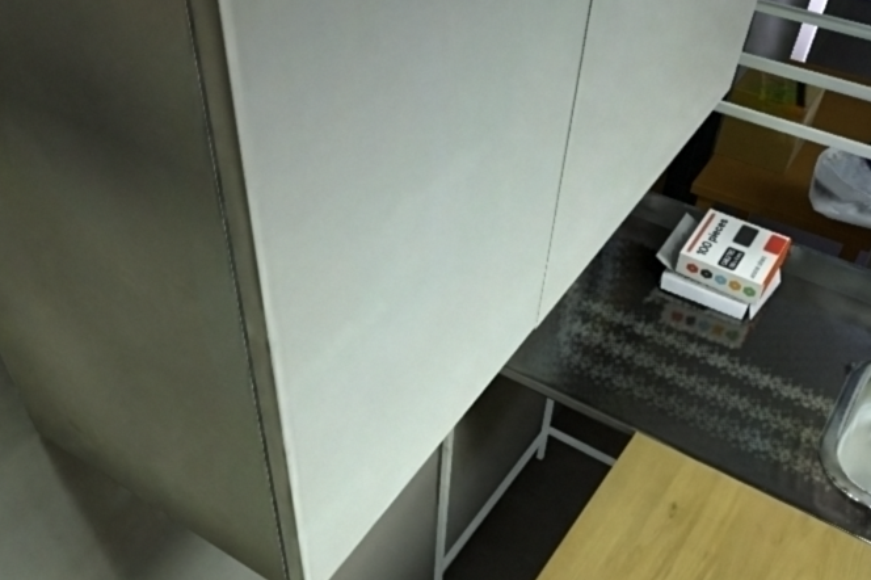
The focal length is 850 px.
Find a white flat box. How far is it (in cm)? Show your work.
Location: (711, 297)
Edges: (661, 276), (746, 310)
Size in pixels = √((746 − 661)² + (310 − 276)²) = 92 px
Real size ≈ 16.6 cm
Distance from the camera = focal length × real size / size in pixels = 850 × 16.6 / 92 = 153.4 cm
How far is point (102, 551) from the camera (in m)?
0.927
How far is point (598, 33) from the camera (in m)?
0.677
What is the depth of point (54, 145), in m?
0.447
